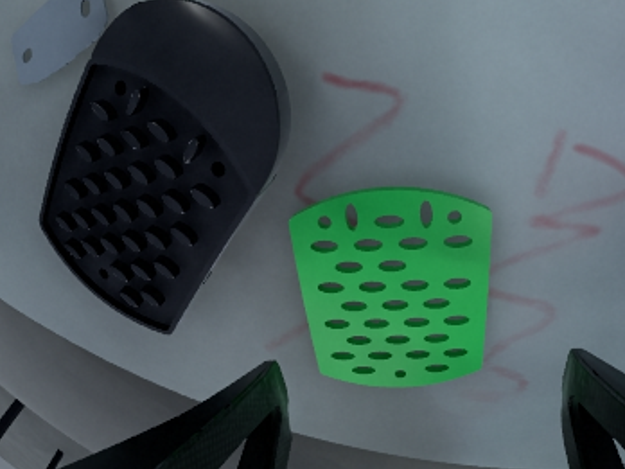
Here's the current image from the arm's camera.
Q: Could you check if the spot at x=164, y=81 is closer to the camera than 0.052 m?
[A] Yes [B] No
A: [B]
Q: How far away from the viewer does the spot at x=69, y=293 sit?
[A] 0.044 m [B] 0.172 m [C] 0.087 m [D] 0.022 m
A: [B]
Q: What is the distance between the camera and the spot at x=70, y=220?
[A] 0.250 m [B] 0.127 m [C] 0.065 m
A: [B]
Q: The spot at x=491, y=412 and the spot at x=40, y=94: which of them is farther from the lens?
[A] the spot at x=40, y=94 [B] the spot at x=491, y=412
A: [B]
Q: Is the camera closer to the spot at x=598, y=6 than to the spot at x=410, y=401?
[A] Yes [B] No
A: [A]
